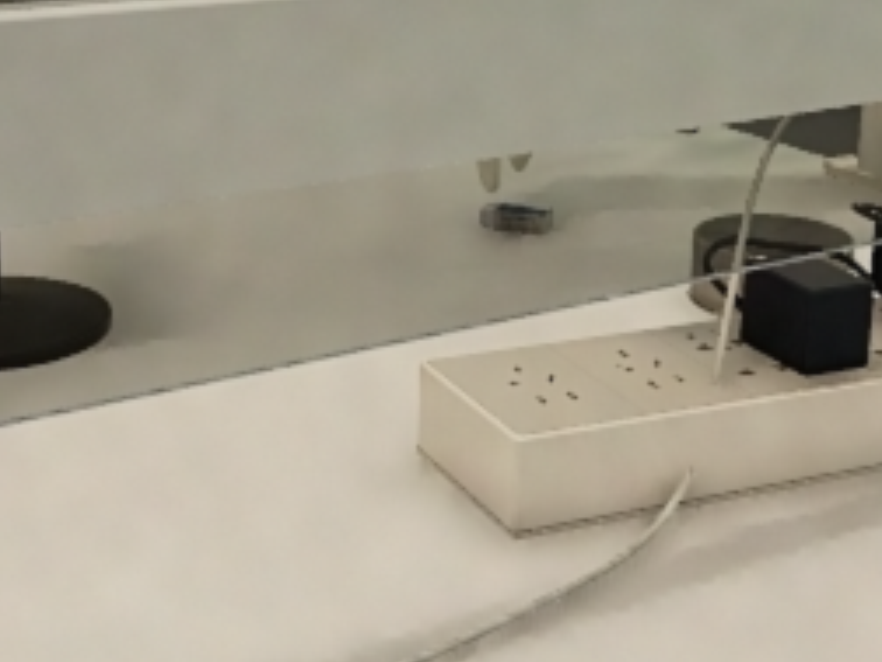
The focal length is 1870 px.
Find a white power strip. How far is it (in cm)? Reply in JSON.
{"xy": [656, 394], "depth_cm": 67.2}
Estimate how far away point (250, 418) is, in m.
0.74
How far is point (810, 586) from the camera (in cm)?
61.4
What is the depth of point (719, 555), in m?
0.64
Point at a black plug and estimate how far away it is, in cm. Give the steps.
Pixel: (813, 327)
Opposite edges: (738, 325), (871, 310)
Span in pixels = √((871 − 738)² + (325 − 310)²) = 134 px
Actual span ≈ 5.3 cm
Distance = focal length × actual span / span in pixels = 1870 × 5.3 / 134 = 74.0 cm
